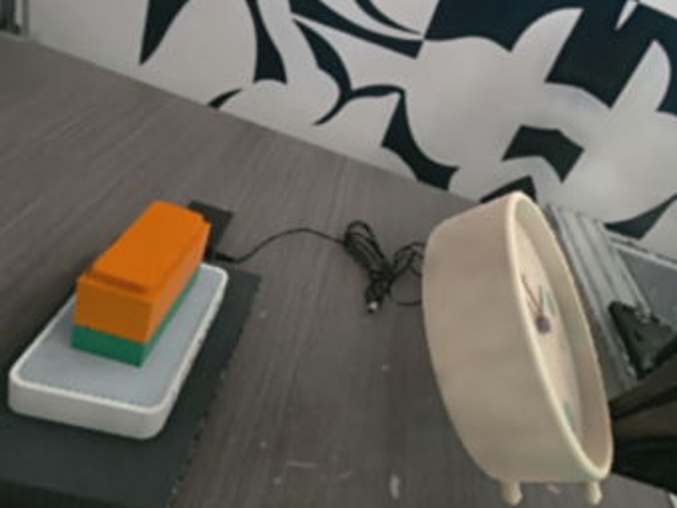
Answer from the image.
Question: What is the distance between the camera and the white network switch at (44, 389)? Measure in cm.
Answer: About 25.7 cm

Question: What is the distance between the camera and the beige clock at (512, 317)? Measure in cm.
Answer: About 16.0 cm

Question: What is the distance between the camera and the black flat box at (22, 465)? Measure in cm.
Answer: About 25.5 cm

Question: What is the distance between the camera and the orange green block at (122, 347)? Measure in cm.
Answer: About 26.7 cm

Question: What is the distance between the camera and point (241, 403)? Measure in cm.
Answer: About 33.2 cm

